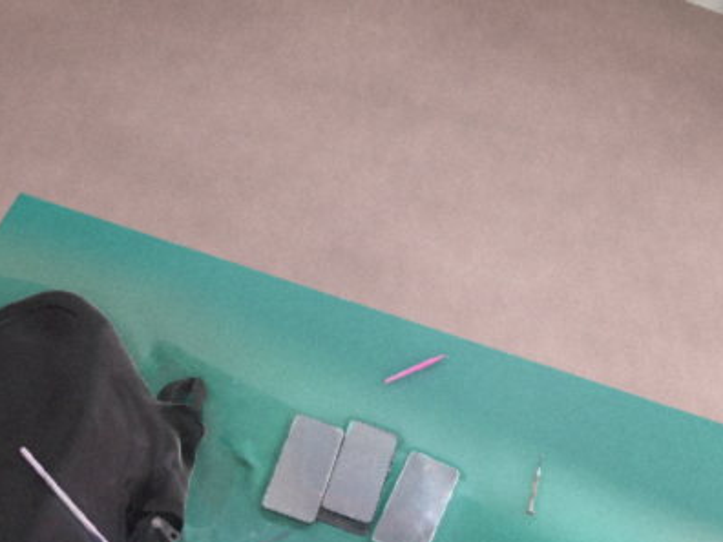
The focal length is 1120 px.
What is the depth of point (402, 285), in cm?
285.7
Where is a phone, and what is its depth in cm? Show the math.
Pixel: (282, 497)
Endpoints: (277, 460), (330, 478)
Size in pixels = sqrt((330 - 277)^2 + (478 - 460)^2) = 56 px
Physical size ≈ 7.8 cm
Depth = focal length * physical size / size in pixels = 1120 * 7.8 / 56 = 156.0 cm
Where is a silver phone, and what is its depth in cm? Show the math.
Pixel: (431, 488)
Endpoints: (390, 495), (440, 518)
Size in pixels = sqrt((440 - 390)^2 + (518 - 495)^2) = 55 px
Physical size ≈ 7.5 cm
Depth = focal length * physical size / size in pixels = 1120 * 7.5 / 55 = 152.7 cm
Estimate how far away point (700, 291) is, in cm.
300.6
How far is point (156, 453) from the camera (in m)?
1.473
